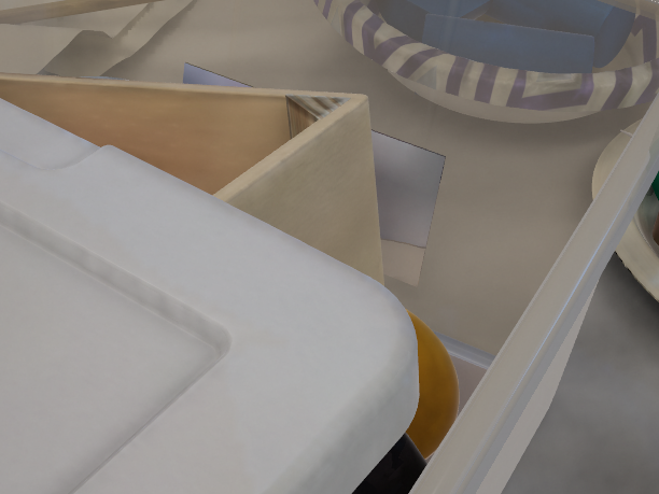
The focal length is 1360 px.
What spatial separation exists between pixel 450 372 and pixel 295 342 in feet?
0.587

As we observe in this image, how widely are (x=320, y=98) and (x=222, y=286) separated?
11.0 cm

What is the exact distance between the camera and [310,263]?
0.205m

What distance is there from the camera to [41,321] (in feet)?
0.651

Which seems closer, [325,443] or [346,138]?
[325,443]

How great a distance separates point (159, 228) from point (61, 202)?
1.7 centimetres

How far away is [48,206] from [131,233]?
15 mm

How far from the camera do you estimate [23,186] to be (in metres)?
0.219

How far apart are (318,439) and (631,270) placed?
9.70 inches

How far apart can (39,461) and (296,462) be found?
3.4 cm

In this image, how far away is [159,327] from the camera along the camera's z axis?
0.198 metres

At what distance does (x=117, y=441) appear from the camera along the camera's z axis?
0.181 m

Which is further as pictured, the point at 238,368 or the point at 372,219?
the point at 372,219

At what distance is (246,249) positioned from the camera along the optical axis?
0.681ft

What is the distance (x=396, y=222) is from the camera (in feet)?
1.260

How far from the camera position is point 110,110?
13.08 inches

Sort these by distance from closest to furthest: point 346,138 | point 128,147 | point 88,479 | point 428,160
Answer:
1. point 88,479
2. point 346,138
3. point 128,147
4. point 428,160

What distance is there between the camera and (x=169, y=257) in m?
0.206

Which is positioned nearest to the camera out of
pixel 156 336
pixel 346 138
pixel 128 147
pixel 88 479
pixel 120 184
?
pixel 88 479

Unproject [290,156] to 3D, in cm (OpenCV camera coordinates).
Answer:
(-0.8, -1.8, 27.2)

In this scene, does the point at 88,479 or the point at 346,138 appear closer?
the point at 88,479

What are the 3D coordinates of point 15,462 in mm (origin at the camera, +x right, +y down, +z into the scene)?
(-41, 28, 178)

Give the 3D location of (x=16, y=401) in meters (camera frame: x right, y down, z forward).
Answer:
(-0.043, 0.021, 0.186)
